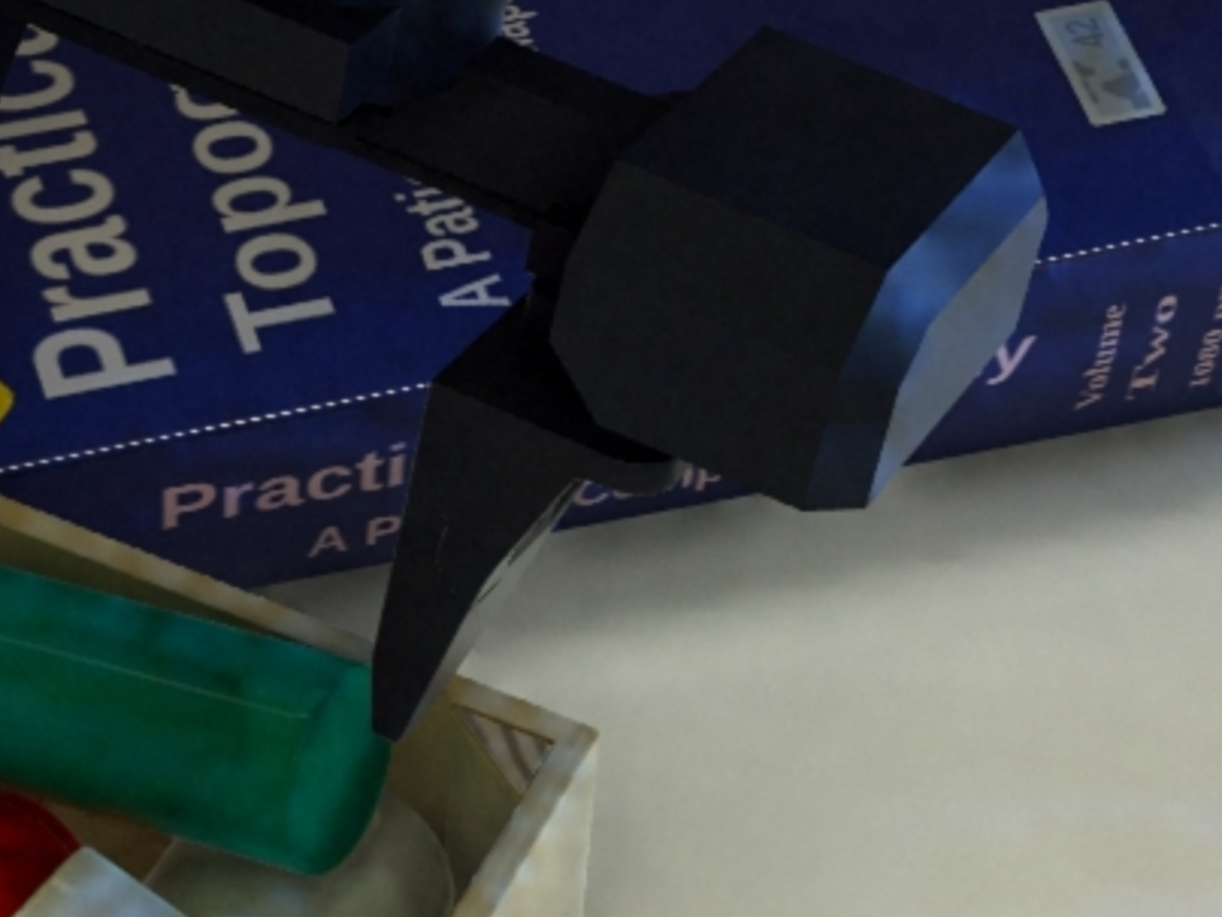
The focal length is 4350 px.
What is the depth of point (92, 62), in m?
0.663
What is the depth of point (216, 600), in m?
0.580
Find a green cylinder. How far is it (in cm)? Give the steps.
Pixel: (143, 749)
Edge pixels: (111, 820), (167, 608)
Span in the image = √((167 - 111)² + (820 - 608)²) = 219 px
Real span ≈ 2.9 cm
Depth = focal length · real span / span in the image = 4350 · 2.9 / 219 = 57.6 cm
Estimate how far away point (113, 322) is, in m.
0.633
